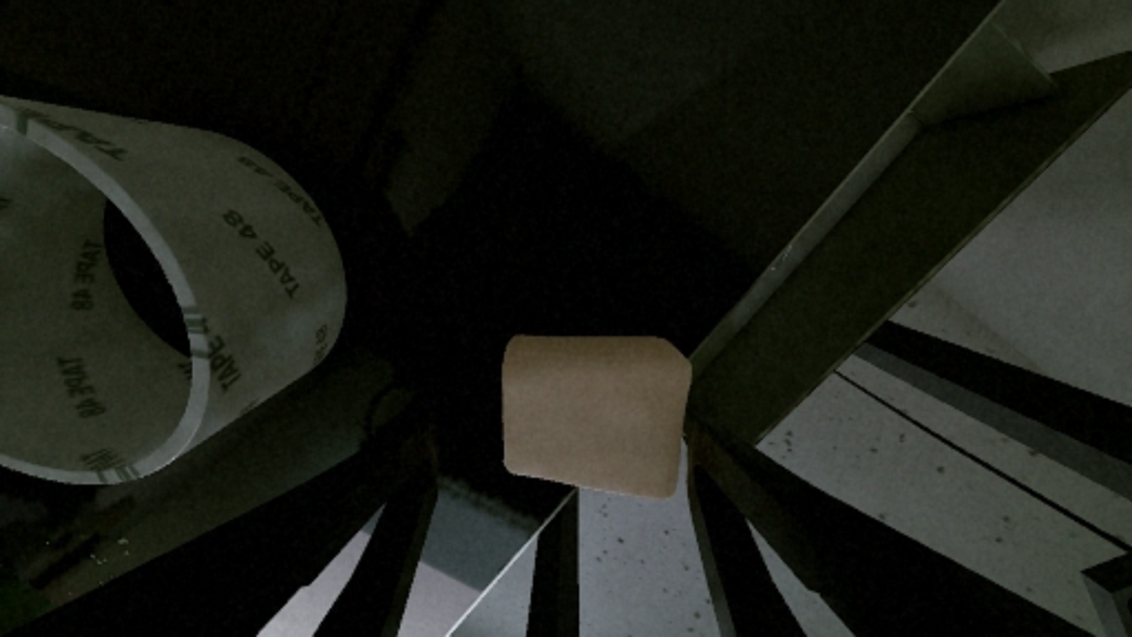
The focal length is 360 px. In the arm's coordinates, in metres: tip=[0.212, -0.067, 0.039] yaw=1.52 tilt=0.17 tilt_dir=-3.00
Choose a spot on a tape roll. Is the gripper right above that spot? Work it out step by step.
Tape roll: pixel (56, 182)
Spot straight below the gripper: (561, 427)
Offset right in the image: about -0.131 m
Offset up in the image: about 0.062 m
Image right, in the arm's axes = (cos(yaw), sin(yaw)) = (cos(1.52), sin(1.52)) = (0.051, 0.999)
Image up, in the arm's axes = (-sin(yaw), cos(yaw)) = (-0.999, 0.051)
Move = offset right * image right + offset up * image up = -0.131 * (0.051, 0.999) + 0.062 * (-0.999, 0.051) = (-0.069, -0.128) m
Target = tip + move = (0.212, -0.067) + (-0.069, -0.128) = (0.143, -0.195) m
Length of the move = sqrt((-0.069)^2 + (-0.128)^2) = 0.145 m
Lined up (within 0.02 m)? 0.145 >= 0.02, so no
